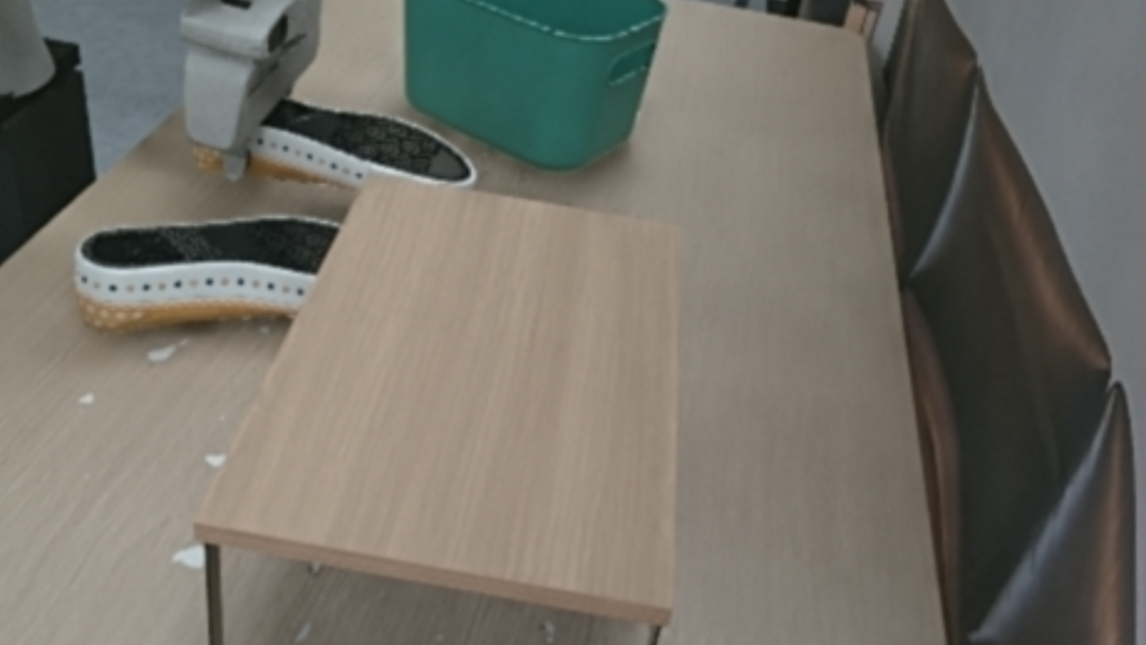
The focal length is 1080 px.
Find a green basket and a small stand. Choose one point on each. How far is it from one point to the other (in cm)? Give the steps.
Green basket: pixel (522, 75), depth ~ 99.0 cm
Small stand: pixel (551, 363), depth ~ 54.9 cm
Gap in the image plane ~ 24.0 cm
Depth gap = 99.0 - 54.9 = 44.1 cm
Total distance = sqrt(gap in the image plane**2 + depth gap**2) = sqrt(24.0**2 + 44.1**2) = 50.2 cm
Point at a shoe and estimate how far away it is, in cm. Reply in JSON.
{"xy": [224, 251], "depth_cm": 77.7}
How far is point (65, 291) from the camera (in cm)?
81.1
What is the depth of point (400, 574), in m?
0.44
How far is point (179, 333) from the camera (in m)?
0.79
